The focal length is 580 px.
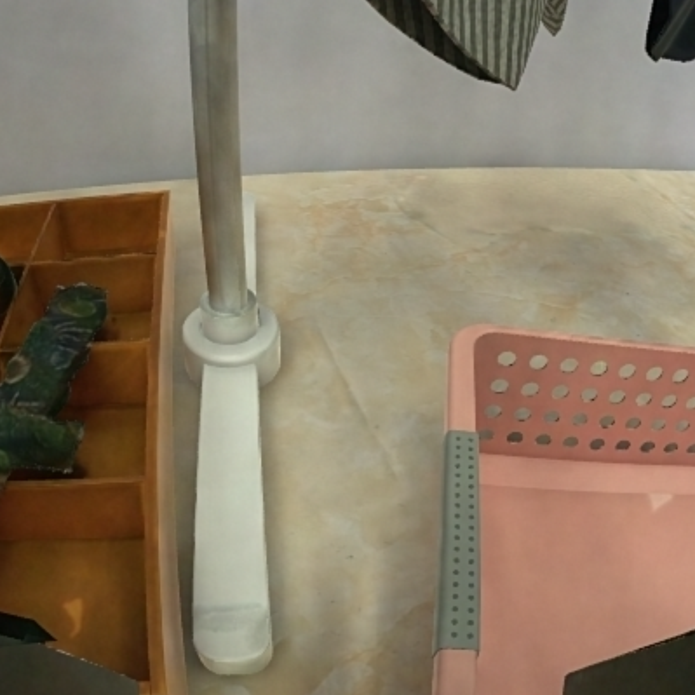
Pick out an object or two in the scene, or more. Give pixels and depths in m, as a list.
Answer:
- pink basket (528, 532): 0.258 m
- white clothes rack (230, 514): 0.237 m

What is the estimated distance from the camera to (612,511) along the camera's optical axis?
26.7 cm

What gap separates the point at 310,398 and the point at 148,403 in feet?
0.34

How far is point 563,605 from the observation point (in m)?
0.23

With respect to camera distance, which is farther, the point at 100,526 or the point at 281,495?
the point at 281,495

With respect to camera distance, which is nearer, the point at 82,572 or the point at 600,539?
the point at 82,572

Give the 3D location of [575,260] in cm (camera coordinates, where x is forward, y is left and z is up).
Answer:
(45.6, -19.3, 7.0)

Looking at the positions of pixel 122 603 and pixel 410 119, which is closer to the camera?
pixel 122 603

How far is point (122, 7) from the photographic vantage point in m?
0.41

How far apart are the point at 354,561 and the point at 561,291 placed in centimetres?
27.2

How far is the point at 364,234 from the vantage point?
0.47 m

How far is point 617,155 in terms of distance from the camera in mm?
631

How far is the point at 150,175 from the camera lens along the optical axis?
0.52 m

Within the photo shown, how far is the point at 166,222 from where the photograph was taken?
0.36 metres

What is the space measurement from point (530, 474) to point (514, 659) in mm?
99

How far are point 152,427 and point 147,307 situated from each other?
0.488 ft

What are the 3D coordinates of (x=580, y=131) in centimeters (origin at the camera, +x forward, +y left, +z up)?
(59.7, -27.4, 24.4)

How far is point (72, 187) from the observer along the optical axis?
510 millimetres
